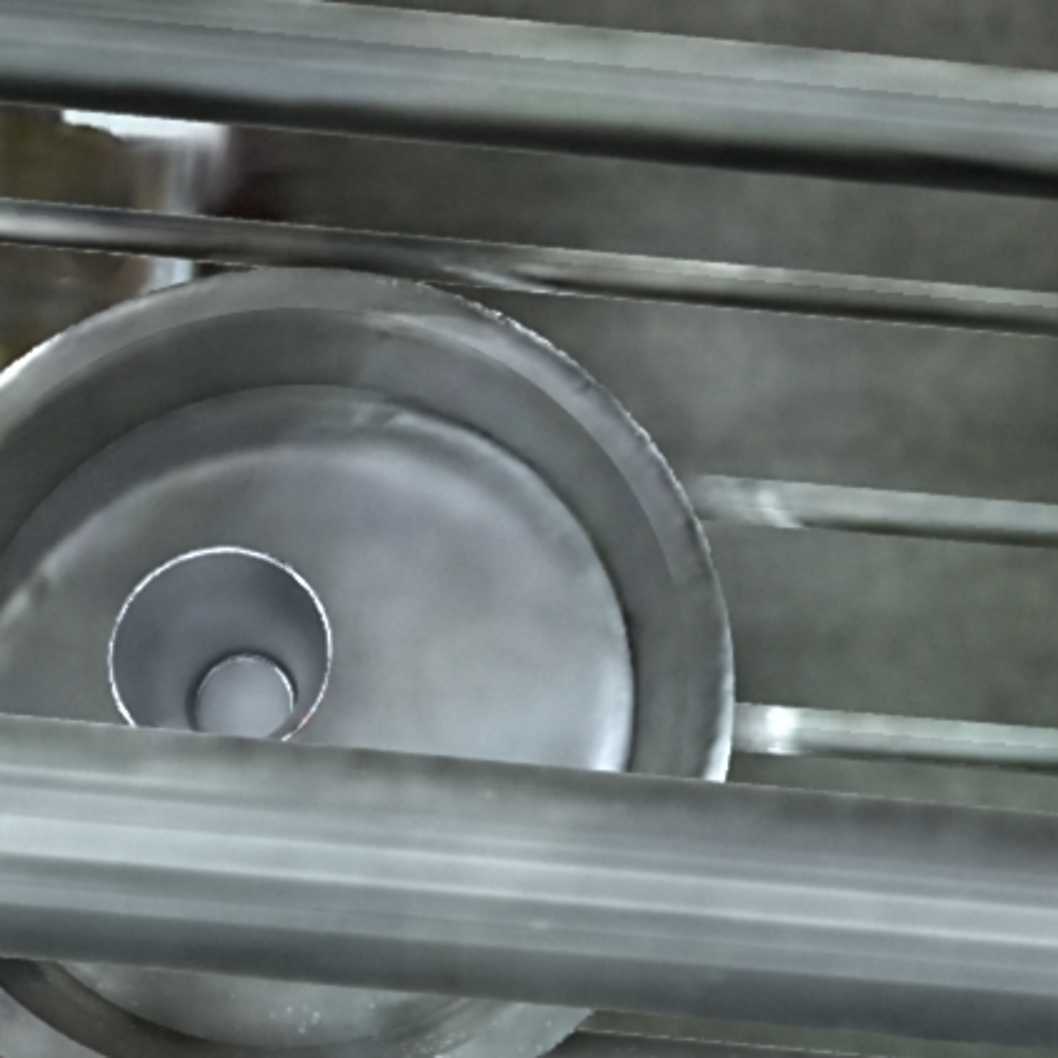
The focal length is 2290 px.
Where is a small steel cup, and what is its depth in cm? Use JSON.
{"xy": [186, 666], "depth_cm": 70.4}
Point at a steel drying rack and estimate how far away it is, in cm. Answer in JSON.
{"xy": [441, 911], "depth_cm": 24.6}
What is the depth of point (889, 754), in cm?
73.6
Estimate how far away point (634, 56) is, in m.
0.293
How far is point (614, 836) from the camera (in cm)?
24.9
